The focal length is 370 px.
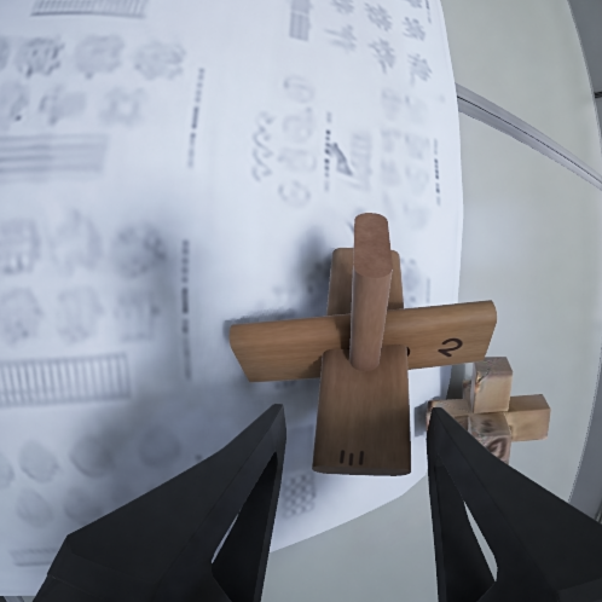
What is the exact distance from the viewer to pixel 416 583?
8.63 inches

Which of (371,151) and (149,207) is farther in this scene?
(371,151)

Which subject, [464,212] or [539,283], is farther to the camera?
[539,283]

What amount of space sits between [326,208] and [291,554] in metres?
0.174

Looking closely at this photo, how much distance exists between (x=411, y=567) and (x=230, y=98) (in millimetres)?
307

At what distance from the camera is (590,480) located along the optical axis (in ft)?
1.531

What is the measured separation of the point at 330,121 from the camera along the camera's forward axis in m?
0.152

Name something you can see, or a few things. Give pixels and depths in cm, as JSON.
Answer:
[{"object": "wooden burr stick", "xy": [370, 304], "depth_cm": 9.2}]

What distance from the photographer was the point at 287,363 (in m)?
0.128

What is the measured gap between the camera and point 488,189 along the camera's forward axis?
0.691 feet

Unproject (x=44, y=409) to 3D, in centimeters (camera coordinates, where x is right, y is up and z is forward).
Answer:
(-9.4, -3.8, 10.8)

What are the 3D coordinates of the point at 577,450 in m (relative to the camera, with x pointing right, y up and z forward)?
(0.356, -0.196, 0.358)

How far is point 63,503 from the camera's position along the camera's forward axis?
0.362 ft

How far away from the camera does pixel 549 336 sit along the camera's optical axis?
269 mm

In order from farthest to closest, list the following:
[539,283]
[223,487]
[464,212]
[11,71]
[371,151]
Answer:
1. [539,283]
2. [464,212]
3. [371,151]
4. [11,71]
5. [223,487]

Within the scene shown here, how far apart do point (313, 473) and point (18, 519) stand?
0.137 meters

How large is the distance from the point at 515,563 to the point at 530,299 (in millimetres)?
254

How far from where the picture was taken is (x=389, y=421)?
102 millimetres
